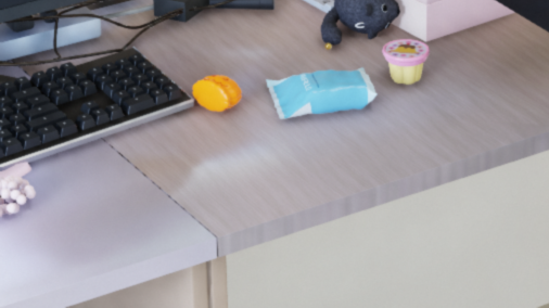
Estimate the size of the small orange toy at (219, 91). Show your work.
Physical size ≈ 5.1 cm
Edge pixels: (198, 102), (236, 83)
Size in the image = √((236 - 198)² + (102 - 83)²) = 42 px
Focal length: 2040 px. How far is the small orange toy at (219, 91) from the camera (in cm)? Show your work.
Depth = focal length × physical size / size in the image = 2040 × 5.1 / 42 = 247.7 cm
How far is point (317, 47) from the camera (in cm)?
257.1
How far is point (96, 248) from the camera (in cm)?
212.6
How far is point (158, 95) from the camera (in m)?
2.385
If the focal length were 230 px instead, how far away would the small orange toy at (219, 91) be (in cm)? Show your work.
Depth = focal length × physical size / size in the image = 230 × 5.1 / 42 = 27.9 cm
